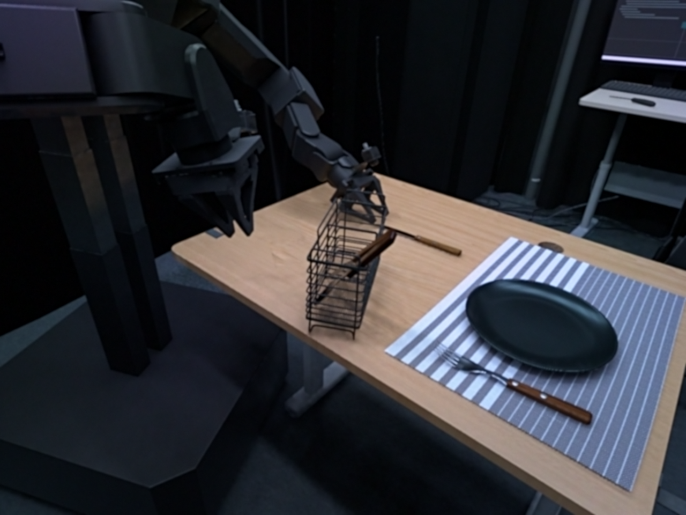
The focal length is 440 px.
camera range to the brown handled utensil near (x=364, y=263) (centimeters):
55.1
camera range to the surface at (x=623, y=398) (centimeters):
55.2
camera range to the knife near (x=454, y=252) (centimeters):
83.8
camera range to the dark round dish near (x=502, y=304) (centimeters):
69.8
